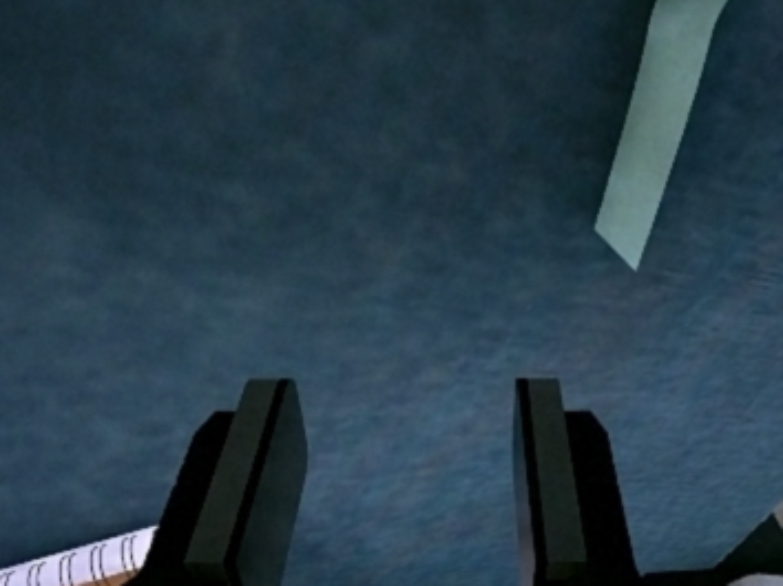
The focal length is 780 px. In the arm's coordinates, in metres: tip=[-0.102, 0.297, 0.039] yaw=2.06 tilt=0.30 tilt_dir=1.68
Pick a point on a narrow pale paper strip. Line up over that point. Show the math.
Narrow pale paper strip: pixel (666, 113)
Going straight down, the gripper lands at: (335, 193)
Error right in the picture: about 0.072 m
Error up in the picture: about 0.015 m
Picture right, in the arm's axes = (cos(yaw), sin(yaw)) = (cos(2.06), sin(2.06)) = (-0.470, 0.883)
Picture up, in the arm's axes = (-sin(yaw), cos(yaw)) = (-0.883, -0.470)
Move = error right * picture right + error up * picture up = 0.072 * (-0.470, 0.883) + 0.015 * (-0.883, -0.470) = (-0.047, 0.057) m
Target = tip + move = (-0.102, 0.297) + (-0.047, 0.057) = (-0.149, 0.354) m
Length of the move = sqrt((-0.047)^2 + 0.057^2) = 0.074 m
Lined up before moving (within 0.02 m)? 0.074 >= 0.02, so no
